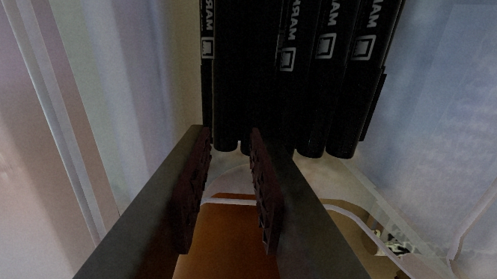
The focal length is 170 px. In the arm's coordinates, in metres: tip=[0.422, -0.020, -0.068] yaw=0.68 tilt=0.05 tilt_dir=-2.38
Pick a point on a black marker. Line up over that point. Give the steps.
Black marker: at (260, 15)
Spot straight below the gripper: (232, 131)
Gap right in the image ≈ 0.010 m
Gap up in the image ≈ 0.051 m
Image right, in the arm's axes = (cos(yaw), sin(yaw)) = (cos(0.68), sin(0.68)) = (0.778, 0.629)
Image up, in the arm's axes = (-sin(yaw), cos(yaw)) = (-0.629, 0.778)
Move = gap right × image right + gap up × image up = 0.010 × (0.778, 0.629) + 0.051 × (-0.629, 0.778) = (-0.024, 0.046) m
New position = tip + move = (0.422, -0.020) + (-0.024, 0.046) = (0.398, 0.026) m
Distance to move = √((-0.024)² + 0.046²) = 0.052 m
Lined up before moving (within 0.02 m)? 0.052 ≥ 0.02, so no
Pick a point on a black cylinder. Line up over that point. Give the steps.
Black cylinder: at (224, 90)
Spot straight below the gripper: (232, 131)
Gap right in the image ≈ -0.004 m
Gap up in the image ≈ 0.022 m
Image right, in the arm's axes = (cos(yaw), sin(yaw)) = (cos(0.68), sin(0.68)) = (0.778, 0.629)
Image up, in the arm's axes = (-sin(yaw), cos(yaw)) = (-0.629, 0.778)
Move = gap right × image right + gap up × image up = -0.004 × (0.778, 0.629) + 0.022 × (-0.629, 0.778) = (-0.017, 0.015) m
New position = tip + move = (0.422, -0.020) + (-0.017, 0.015) = (0.405, -0.005) m
Distance to move = √((-0.017)² + 0.015²) = 0.023 m
Lined up before moving (within 0.02 m)? 0.023 ≥ 0.02, so no
